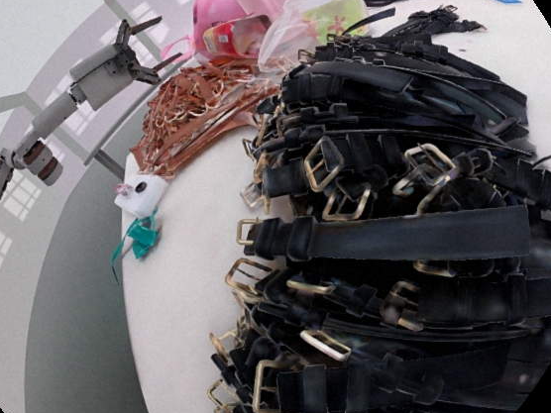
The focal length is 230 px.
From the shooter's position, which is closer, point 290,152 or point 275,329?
point 275,329

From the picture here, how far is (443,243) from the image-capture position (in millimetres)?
70

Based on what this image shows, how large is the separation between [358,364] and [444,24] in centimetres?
44.3

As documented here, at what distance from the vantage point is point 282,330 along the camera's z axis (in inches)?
3.92

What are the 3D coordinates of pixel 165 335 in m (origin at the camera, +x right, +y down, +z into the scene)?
(-0.103, 0.126, 0.181)

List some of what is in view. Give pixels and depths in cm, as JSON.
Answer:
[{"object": "brown strap", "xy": [166, 145], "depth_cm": 34.5}, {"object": "teal fabric strip", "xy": [140, 238], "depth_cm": 25.6}, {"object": "black strap", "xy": [339, 382], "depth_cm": 6.9}]

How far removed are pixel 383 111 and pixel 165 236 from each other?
269 millimetres

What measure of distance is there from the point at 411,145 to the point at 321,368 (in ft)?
0.42

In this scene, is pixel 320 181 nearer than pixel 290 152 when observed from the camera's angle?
Yes

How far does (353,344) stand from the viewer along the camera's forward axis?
9.3 centimetres

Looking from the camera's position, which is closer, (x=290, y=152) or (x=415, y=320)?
(x=415, y=320)

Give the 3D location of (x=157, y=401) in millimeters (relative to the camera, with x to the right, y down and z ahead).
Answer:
(-103, 182, 139)

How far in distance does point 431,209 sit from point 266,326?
10.1 centimetres

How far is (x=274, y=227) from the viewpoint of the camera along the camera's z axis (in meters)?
0.12

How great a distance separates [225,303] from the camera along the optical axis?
0.569ft

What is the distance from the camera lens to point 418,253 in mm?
75

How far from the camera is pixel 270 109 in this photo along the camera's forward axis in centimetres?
22.3

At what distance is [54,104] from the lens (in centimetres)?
20.5
